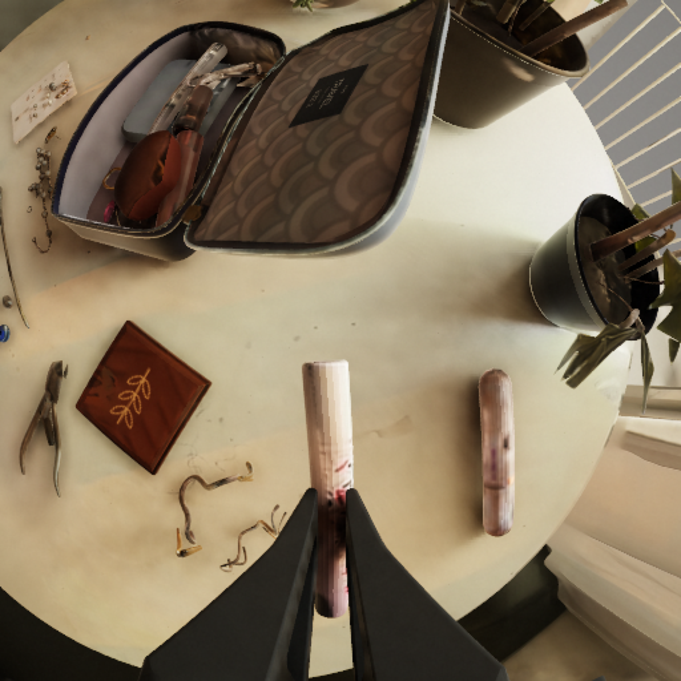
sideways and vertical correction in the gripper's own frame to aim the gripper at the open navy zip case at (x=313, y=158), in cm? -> Left by 0.8 cm, up by 10.7 cm.
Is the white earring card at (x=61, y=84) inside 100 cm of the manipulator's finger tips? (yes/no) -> Yes.
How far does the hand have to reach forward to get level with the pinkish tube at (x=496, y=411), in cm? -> 9.8 cm.
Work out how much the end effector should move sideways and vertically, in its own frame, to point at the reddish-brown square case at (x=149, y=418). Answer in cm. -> Left by 11.8 cm, down by 3.2 cm.
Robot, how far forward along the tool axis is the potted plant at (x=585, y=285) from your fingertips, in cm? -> 9.2 cm.
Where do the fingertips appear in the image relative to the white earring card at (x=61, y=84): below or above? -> Below.
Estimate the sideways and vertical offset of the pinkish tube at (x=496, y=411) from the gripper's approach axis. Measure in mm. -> Right by 105 mm, down by 35 mm.
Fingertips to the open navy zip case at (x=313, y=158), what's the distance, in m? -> 0.128 m.
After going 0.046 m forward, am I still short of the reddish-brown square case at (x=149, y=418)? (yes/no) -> Yes.
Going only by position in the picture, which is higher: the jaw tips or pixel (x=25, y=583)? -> The jaw tips.
